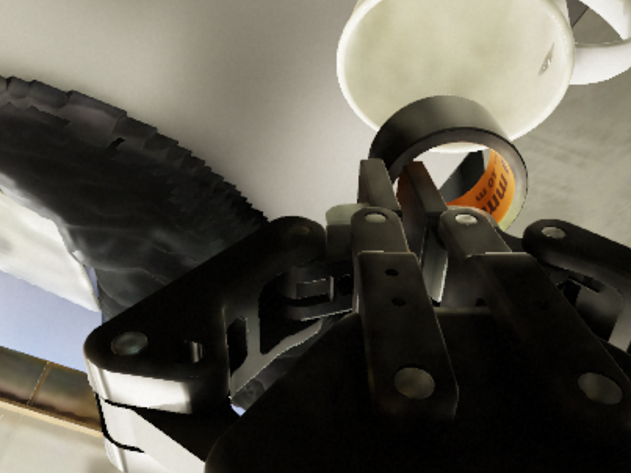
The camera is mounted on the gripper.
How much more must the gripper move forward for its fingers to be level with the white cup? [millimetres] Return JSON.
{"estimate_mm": 114}

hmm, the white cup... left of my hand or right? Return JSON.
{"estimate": "right"}

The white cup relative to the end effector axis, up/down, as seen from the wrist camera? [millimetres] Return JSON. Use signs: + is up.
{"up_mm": 32}

